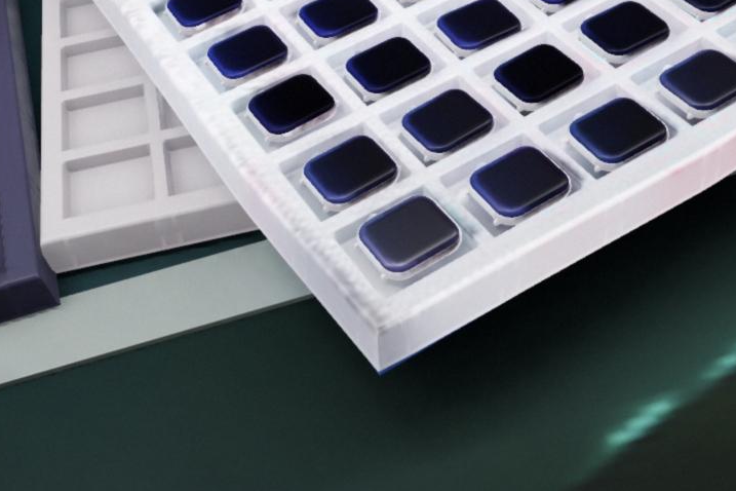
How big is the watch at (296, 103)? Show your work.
Actual size ≈ 4.4 cm
Edge pixels: (256, 125), (326, 88)
Apparent size = √((326 − 256)² + (125 − 88)²) = 79 px
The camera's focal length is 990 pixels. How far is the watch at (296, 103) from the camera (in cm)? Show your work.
Distance = focal length × actual size ÷ apparent size = 990 × 4.4 ÷ 79 = 55.1 cm
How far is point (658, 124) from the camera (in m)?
0.507
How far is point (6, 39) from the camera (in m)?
0.699
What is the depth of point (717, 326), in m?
0.513
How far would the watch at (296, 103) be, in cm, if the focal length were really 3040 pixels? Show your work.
Distance = focal length × actual size ÷ apparent size = 3040 × 4.4 ÷ 79 = 169.3 cm
